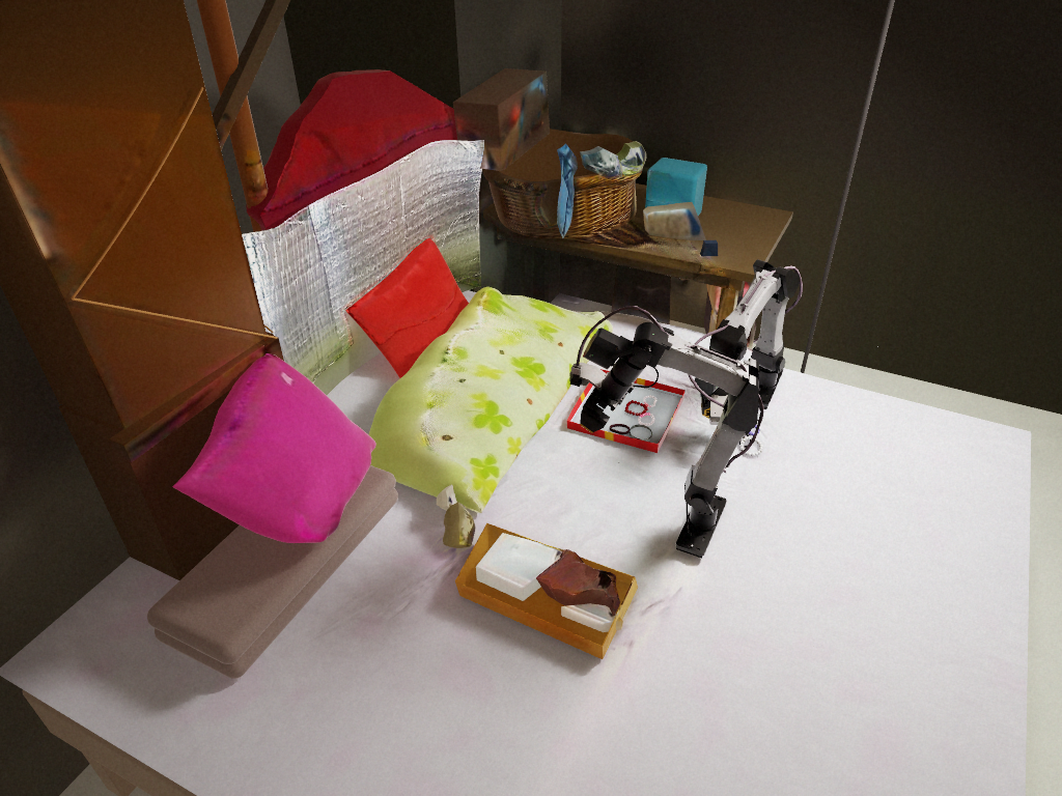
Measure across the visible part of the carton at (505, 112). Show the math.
Physical size ≈ 25.8 cm
Edge pixels: (485, 81), (530, 149)
Apparent size = sqrt((530 - 485)^2 + (149 - 81)^2) = 82 px
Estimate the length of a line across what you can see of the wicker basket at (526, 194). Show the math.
Physical size ≈ 50.1 cm
Edge pixels: (486, 178), (635, 191)
Apparent size = sqrt((635 - 486)^2 + (191 - 178)^2) = 150 px
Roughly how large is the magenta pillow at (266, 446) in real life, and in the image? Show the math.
Physical size ≈ 34.5 cm
Edge pixels: (215, 416), (351, 497)
Apparent size = sqrt((351 - 215)^2 + (497 - 416)^2) = 158 px
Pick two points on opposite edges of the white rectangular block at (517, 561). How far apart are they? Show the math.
Physical size ≈ 13.4 cm
Edge pixels: (504, 592), (528, 540)
Apparent size = sqrt((528 - 504)^2 + (592 - 540)^2) = 57 px
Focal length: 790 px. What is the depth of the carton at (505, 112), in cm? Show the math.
Distance from the camera = focal length * physical size / apparent size = 790 * 25.8 / 82 = 248.6 cm
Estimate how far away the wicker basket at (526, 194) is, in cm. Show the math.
Distance from the camera = focal length * physical size / apparent size = 790 * 50.1 / 150 = 263.9 cm
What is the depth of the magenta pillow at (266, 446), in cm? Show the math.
Distance from the camera = focal length * physical size / apparent size = 790 * 34.5 / 158 = 172.5 cm
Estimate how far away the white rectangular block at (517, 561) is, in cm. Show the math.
Distance from the camera = focal length * physical size / apparent size = 790 * 13.4 / 57 = 185.7 cm
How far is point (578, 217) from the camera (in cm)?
254.5
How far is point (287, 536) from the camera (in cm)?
164.9
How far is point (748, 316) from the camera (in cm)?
198.3
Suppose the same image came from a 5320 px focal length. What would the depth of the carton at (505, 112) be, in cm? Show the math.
Distance from the camera = focal length * physical size / apparent size = 5320 * 25.8 / 82 = 1673.9 cm
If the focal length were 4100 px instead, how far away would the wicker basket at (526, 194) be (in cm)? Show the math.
Distance from the camera = focal length * physical size / apparent size = 4100 * 50.1 / 150 = 1369.4 cm
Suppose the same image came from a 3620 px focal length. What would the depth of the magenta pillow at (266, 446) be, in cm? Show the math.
Distance from the camera = focal length * physical size / apparent size = 3620 * 34.5 / 158 = 790.4 cm
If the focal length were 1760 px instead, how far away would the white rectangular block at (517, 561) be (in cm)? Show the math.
Distance from the camera = focal length * physical size / apparent size = 1760 * 13.4 / 57 = 413.8 cm
